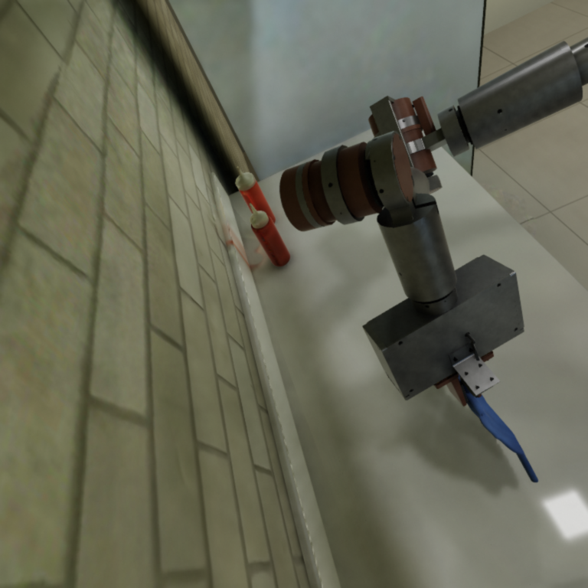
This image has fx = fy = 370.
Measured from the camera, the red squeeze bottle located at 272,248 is eight hundred seventy-five millimetres away.
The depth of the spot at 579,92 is four hundred thirty-four millimetres.
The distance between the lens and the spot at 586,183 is one thousand eight hundred fourteen millimetres.
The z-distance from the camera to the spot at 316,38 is nine hundred seventy-one millimetres.
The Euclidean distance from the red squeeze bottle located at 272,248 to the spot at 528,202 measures one thousand six hundred thirteen millimetres.
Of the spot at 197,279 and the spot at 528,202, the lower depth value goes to the spot at 197,279.
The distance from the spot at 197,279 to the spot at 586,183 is two thousand seventy-three millimetres.
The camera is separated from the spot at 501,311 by three hundred sixty millimetres.
